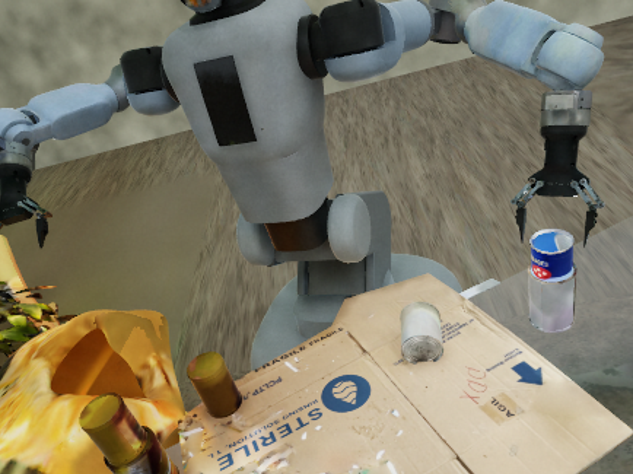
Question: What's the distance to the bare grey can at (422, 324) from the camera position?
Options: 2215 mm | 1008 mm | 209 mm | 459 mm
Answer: 1008 mm

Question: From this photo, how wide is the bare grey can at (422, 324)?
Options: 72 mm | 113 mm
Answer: 72 mm

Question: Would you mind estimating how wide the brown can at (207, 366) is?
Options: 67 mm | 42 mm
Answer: 67 mm

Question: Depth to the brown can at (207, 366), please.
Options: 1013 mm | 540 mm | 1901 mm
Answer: 1013 mm

